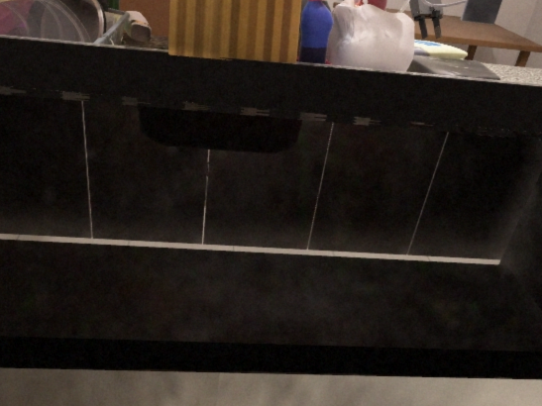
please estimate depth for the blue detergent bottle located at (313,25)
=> Approximately 111.3 centimeters.
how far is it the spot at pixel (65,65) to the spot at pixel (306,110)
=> Approximately 53.7 centimeters.
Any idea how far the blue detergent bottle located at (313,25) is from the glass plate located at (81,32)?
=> Approximately 49.8 centimeters.
